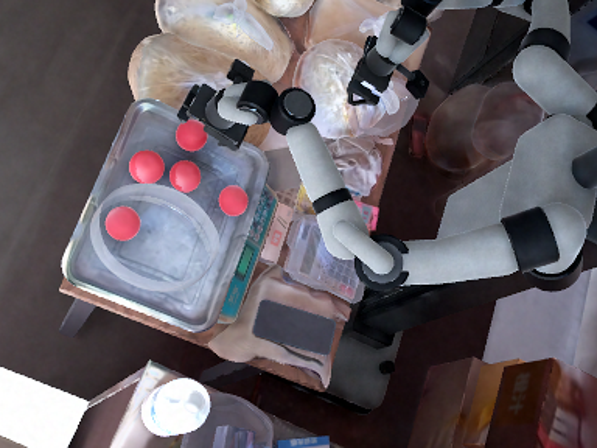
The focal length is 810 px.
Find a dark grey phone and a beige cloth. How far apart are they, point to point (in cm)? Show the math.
Dark grey phone: at (307, 333), depth ~ 156.5 cm
Beige cloth: at (321, 302), depth ~ 161.1 cm
Gap in the image plane ~ 6.3 cm
Depth gap = 161.1 - 156.5 = 4.6 cm
Straight-line distance = sqrt(gap in the image plane**2 + depth gap**2) = sqrt(6.3**2 + 4.6**2) = 7.8 cm
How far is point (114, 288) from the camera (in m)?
1.413
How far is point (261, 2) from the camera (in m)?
1.761
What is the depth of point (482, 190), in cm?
154.9
